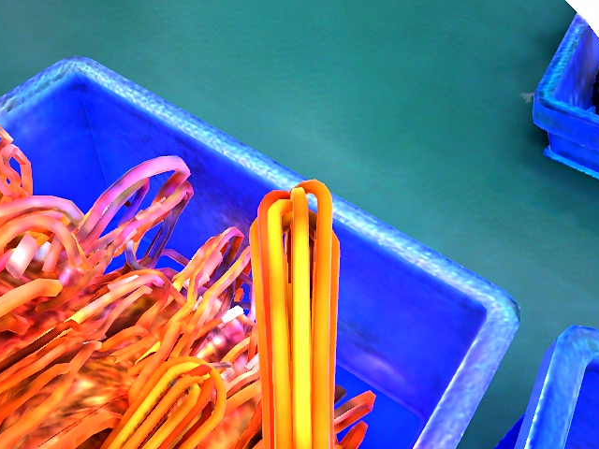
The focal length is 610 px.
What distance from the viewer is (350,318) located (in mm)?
385

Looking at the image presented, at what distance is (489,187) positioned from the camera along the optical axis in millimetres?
555

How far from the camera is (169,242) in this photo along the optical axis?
46.3cm

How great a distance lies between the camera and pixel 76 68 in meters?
0.387

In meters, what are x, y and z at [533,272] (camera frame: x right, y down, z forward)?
(0.191, 0.039, 0.501)

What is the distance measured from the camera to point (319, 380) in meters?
0.157

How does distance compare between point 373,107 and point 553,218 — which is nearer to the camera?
point 553,218

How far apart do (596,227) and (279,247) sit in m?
0.441

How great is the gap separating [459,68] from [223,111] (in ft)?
0.862

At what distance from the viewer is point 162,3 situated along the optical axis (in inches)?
27.29

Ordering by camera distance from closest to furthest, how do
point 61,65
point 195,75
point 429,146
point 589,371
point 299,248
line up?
point 299,248 < point 589,371 < point 61,65 < point 429,146 < point 195,75

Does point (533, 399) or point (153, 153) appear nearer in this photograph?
point (533, 399)

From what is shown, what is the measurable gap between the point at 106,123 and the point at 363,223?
0.196 m

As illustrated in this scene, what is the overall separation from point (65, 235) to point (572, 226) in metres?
0.433

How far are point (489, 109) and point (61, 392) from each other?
0.511m

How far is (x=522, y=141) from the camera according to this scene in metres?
0.596

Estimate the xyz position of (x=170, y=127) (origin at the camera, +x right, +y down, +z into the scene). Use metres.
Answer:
(-0.078, -0.059, 0.366)

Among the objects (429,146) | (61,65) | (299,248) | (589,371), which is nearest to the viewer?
(299,248)

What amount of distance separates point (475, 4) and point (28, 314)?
65.4cm

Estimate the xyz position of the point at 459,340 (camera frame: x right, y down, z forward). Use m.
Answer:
(0.087, 0.063, 0.334)

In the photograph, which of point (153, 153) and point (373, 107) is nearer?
point (153, 153)

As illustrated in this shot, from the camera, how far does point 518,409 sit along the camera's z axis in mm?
428

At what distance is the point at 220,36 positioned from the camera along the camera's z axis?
0.663 meters
